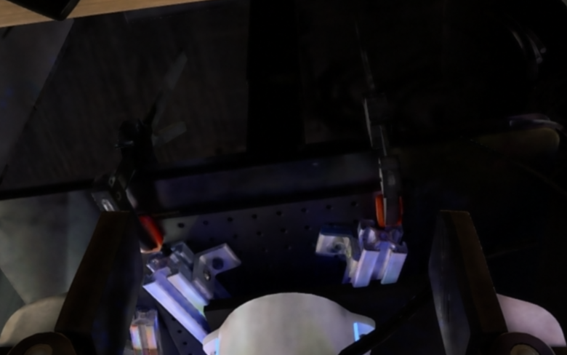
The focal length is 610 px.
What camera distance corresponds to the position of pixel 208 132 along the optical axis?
4.836ft

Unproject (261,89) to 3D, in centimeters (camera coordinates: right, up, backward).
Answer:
(-3.1, 12.2, -85.1)

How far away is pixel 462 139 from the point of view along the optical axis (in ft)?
1.843

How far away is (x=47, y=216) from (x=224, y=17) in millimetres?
750

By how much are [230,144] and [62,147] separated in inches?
15.95

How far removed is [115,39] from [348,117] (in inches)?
21.69

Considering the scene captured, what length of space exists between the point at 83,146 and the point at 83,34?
0.306 metres

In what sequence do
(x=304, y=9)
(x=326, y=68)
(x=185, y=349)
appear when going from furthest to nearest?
(x=326, y=68), (x=304, y=9), (x=185, y=349)

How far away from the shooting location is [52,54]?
111.1cm

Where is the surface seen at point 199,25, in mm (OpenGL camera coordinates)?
(-176, 318, -1289)

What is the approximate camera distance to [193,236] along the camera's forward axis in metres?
0.645

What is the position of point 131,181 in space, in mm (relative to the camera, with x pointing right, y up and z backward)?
(-150, -4, -611)

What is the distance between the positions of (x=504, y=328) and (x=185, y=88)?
1.321 metres

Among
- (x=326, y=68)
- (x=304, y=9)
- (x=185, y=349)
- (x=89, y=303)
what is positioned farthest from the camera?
(x=326, y=68)

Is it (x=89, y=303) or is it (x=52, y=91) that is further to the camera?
(x=52, y=91)

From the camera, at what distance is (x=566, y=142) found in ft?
4.785

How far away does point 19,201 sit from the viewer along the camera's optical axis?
2.048 feet

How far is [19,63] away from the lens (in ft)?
3.213

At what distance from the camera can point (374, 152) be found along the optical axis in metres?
0.590

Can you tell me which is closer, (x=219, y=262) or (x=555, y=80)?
(x=219, y=262)

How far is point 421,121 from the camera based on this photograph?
1.462 m

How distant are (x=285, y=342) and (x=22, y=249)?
305 millimetres

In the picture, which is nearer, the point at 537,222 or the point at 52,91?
the point at 537,222
